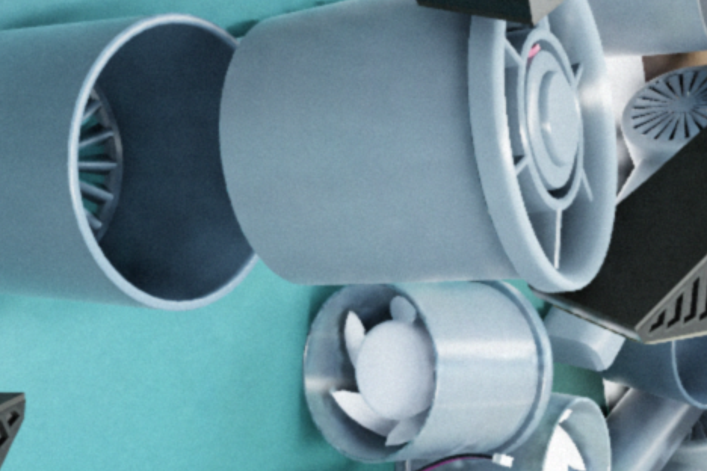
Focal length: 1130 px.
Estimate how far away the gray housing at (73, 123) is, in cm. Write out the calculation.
True size ~ 5.6 cm
Edge pixels: (66, 24), (87, 303)
Size in the image = sqrt((87 - 66)**2 + (303 - 24)**2) = 280 px
Depth = focal length * true size / size in the image = 1130 * 5.6 / 280 = 22.6 cm
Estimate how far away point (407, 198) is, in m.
0.18
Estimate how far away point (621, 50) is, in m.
0.50
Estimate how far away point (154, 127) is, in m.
0.27
